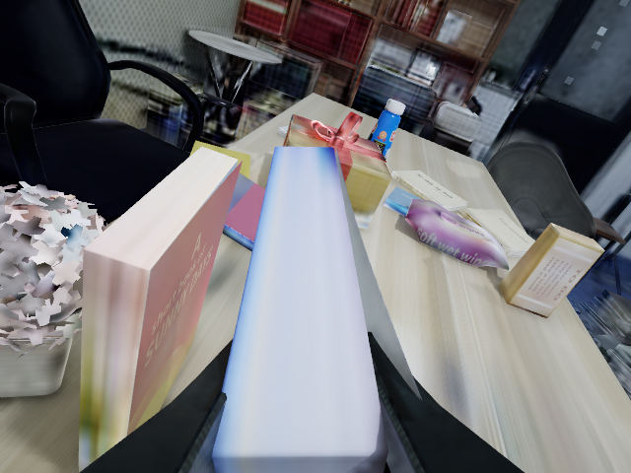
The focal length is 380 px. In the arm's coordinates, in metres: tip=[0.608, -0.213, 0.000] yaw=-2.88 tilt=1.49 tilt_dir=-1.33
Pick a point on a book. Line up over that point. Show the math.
Book: pixel (125, 306)
Going straight down, the gripper lands at: (257, 446)
Offset right in the image ≈ -0.066 m
Offset up in the image ≈ 0.067 m
Image right, in the arm's axes = (cos(yaw), sin(yaw)) = (cos(-2.88), sin(-2.88)) = (-0.966, -0.259)
Image up, in the arm's axes = (-sin(yaw), cos(yaw)) = (0.259, -0.966)
Move = offset right × image right + offset up × image up = -0.066 × (-0.966, -0.259) + 0.067 × (0.259, -0.966) = (0.081, -0.048) m
Target = tip + move = (0.608, -0.213) + (0.081, -0.048) = (0.689, -0.261) m
Distance to move = √(0.081² + (-0.048)²) = 0.094 m
Already lined up (within 0.02 m)? 0.094 ≥ 0.02, so no
